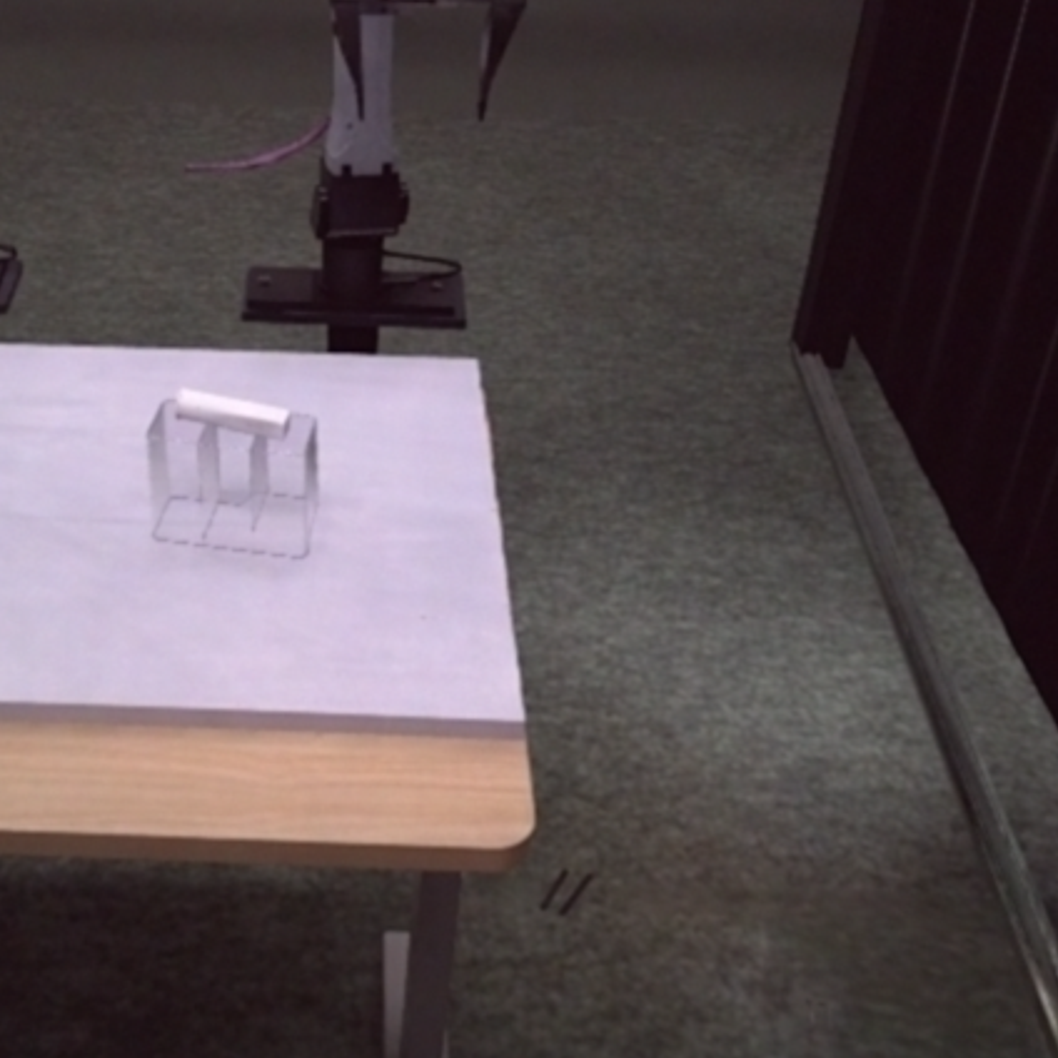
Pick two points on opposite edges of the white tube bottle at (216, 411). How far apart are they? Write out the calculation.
Actual size ≈ 8.9 cm
Opposite edges: (177, 404), (289, 426)
Size in the image = sqrt((289 - 177)^2 + (426 - 404)^2) = 114 px
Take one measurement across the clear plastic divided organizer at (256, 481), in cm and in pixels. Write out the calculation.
Actual size ≈ 13.6 cm
Opposite edges: (147, 469), (318, 488)
Size in the image = sqrt((318 - 147)^2 + (488 - 469)^2) = 172 px
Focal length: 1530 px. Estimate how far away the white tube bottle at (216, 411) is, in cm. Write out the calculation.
Depth = focal length * actual size / size in the image = 1530 * 8.9 / 114 = 119.4 cm
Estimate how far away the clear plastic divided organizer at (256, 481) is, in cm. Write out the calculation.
Depth = focal length * actual size / size in the image = 1530 * 13.6 / 172 = 121.0 cm
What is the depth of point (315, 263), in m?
2.98
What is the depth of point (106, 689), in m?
1.10
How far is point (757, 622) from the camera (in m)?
2.14
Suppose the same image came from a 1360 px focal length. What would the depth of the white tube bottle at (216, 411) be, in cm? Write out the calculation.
Depth = focal length * actual size / size in the image = 1360 * 8.9 / 114 = 106.2 cm
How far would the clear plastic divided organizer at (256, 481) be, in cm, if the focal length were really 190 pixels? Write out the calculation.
Depth = focal length * actual size / size in the image = 190 * 13.6 / 172 = 15.0 cm
